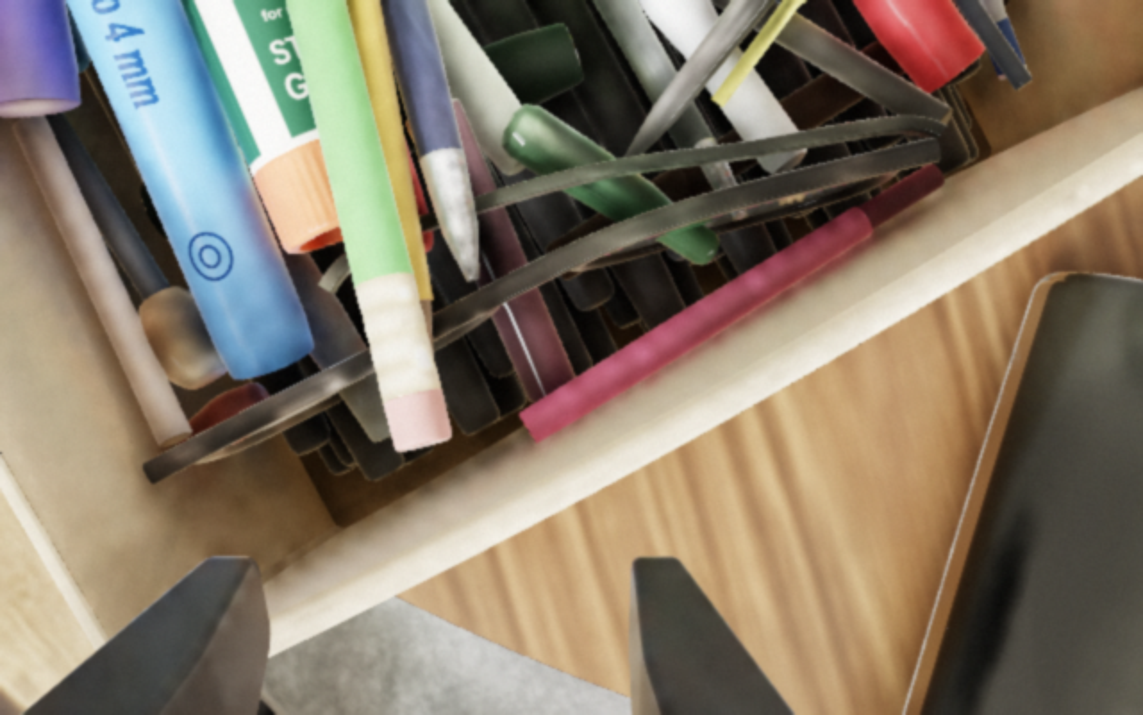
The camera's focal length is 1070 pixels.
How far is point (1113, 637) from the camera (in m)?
0.217
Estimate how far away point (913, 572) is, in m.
0.249
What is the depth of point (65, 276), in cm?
18.8
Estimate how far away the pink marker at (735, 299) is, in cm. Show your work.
True span: about 9.0 cm
Edge pixels: (527, 430), (940, 171)
Span in the image = sqrt((940 - 527)^2 + (430 - 171)^2) = 487 px
Depth = focal length * true span / span in the image = 1070 * 9.0 / 487 = 19.8 cm
